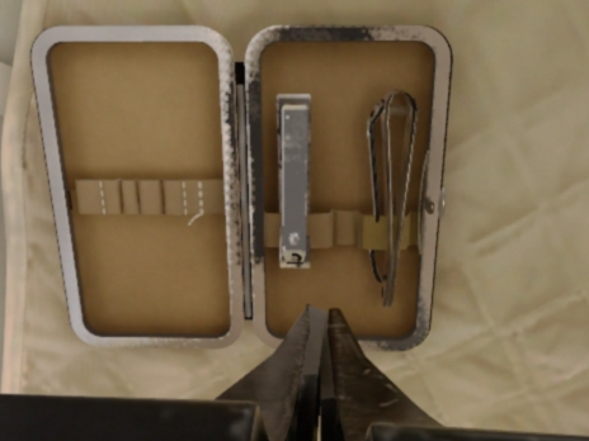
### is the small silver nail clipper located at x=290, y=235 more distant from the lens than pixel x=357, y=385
yes

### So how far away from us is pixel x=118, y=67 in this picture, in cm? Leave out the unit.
17.0

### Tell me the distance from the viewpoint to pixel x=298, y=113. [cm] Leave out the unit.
16.8

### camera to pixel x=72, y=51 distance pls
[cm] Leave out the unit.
16.8

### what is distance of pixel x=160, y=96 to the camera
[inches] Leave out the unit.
6.8

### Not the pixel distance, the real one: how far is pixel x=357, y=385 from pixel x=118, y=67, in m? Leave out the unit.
0.125

